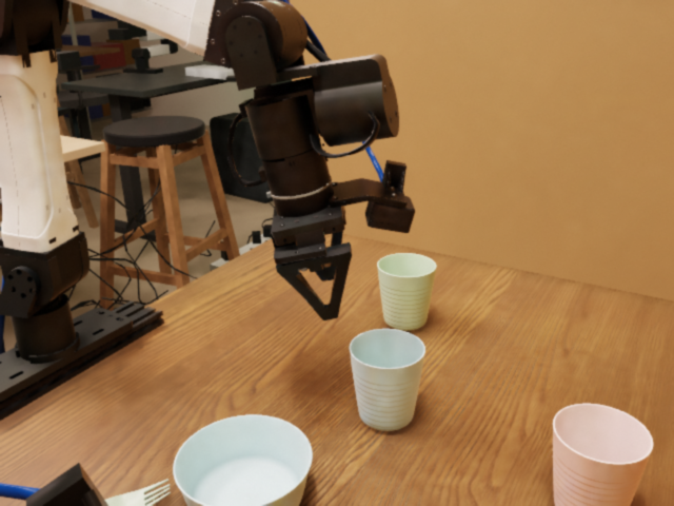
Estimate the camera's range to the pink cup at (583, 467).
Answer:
499 mm
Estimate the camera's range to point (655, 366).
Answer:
757 mm
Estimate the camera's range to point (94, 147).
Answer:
1884 mm
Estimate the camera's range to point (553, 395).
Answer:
707 mm
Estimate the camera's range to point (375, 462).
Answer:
615 mm
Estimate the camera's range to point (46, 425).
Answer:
675 mm
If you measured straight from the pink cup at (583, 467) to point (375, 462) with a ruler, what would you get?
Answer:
196 mm
